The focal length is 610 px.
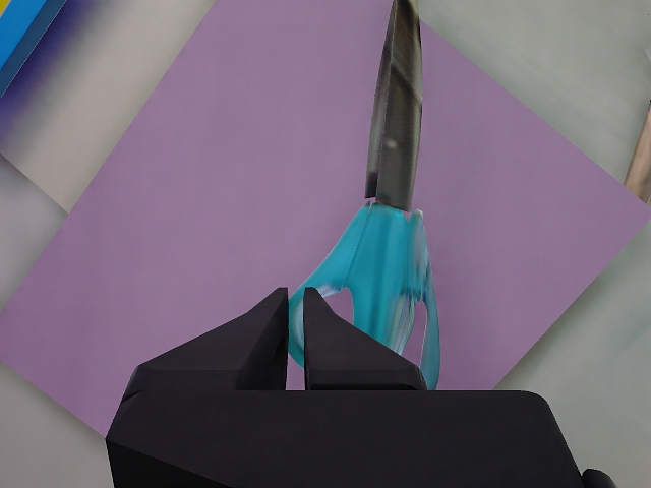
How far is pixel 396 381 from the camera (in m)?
0.100

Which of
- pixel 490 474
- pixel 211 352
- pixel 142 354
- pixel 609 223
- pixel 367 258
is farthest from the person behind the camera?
pixel 142 354

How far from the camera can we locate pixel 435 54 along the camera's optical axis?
0.216 metres

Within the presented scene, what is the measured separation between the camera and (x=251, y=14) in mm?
218

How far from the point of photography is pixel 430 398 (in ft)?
0.318

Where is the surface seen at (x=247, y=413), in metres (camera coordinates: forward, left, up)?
(0.095, 0.012, -0.027)

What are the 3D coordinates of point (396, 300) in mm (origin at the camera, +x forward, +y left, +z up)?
(177, -21, -16)

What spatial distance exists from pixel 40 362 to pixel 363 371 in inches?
7.67

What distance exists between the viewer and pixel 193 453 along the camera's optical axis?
3.57 inches

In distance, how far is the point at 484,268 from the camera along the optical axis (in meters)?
0.229

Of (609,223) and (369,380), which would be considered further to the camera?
(609,223)

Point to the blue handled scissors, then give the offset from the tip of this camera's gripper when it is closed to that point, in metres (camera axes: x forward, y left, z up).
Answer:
(381, 299), offset (-0.003, -0.025, 0.002)

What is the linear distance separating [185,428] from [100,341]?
0.551 ft

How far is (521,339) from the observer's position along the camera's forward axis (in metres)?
0.232

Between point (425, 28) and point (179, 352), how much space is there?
0.154 metres

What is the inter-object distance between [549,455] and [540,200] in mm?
151

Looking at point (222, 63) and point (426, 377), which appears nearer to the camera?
point (426, 377)

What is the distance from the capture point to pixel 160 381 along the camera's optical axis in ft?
0.327
